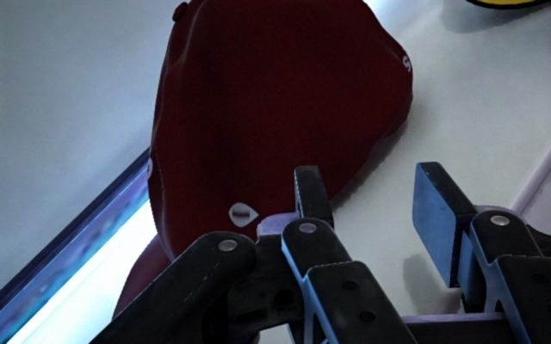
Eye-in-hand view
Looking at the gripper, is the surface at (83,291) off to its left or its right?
I'm going with left.
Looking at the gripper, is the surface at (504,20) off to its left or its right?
I'm going with right.
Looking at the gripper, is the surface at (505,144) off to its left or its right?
I'm going with right.
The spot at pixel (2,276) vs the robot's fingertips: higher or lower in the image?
In the image, the spot at pixel (2,276) appears lower than the robot's fingertips.
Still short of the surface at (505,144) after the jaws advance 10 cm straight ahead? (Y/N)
N
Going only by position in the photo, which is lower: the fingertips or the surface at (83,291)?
The surface at (83,291) is lower in the photo.
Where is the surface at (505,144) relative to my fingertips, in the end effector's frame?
It's 7.6 cm right, 1.1 cm down and 7.0 cm forward in the gripper's frame.
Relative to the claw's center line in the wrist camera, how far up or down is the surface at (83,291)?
The surface at (83,291) is 24.0 cm down.
